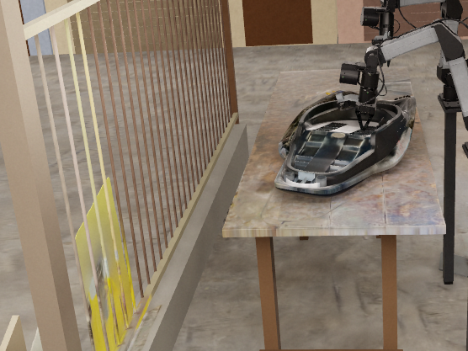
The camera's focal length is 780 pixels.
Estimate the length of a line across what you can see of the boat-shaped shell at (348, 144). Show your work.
Actual size ≈ 43.9 cm
Edge pixels: (280, 139), (406, 150)
Size in pixels = √((406 - 280)² + (150 - 139)²) = 126 px
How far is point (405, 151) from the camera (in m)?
2.536
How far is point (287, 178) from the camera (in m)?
2.359
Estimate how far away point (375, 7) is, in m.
3.015
